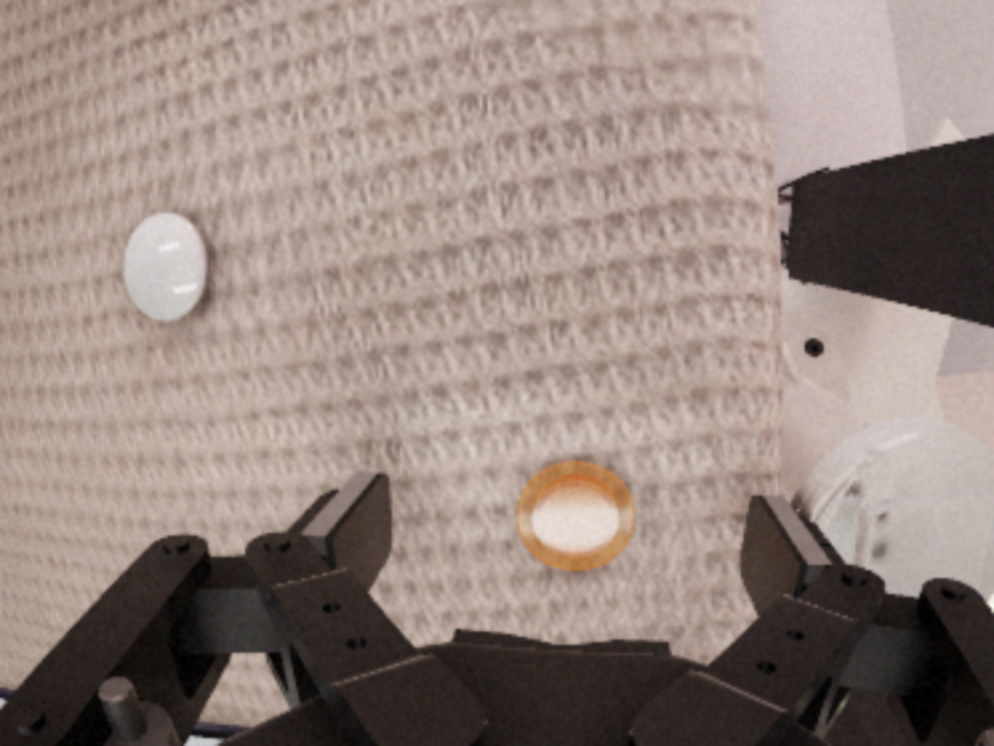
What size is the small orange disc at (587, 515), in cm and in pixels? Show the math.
Physical span ≈ 2.9 cm
Edges: (516, 515), (633, 515)
Apparent span = 633 − 516 = 117 px
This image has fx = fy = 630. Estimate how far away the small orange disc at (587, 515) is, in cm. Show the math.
Depth = focal length × physical span ÷ apparent span = 630 × 2.9 ÷ 117 = 15.6 cm
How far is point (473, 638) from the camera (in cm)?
8.5
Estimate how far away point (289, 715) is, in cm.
6.4
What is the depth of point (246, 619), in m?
0.096
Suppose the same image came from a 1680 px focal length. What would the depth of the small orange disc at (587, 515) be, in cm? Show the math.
Depth = focal length × physical span ÷ apparent span = 1680 × 2.9 ÷ 117 = 41.6 cm
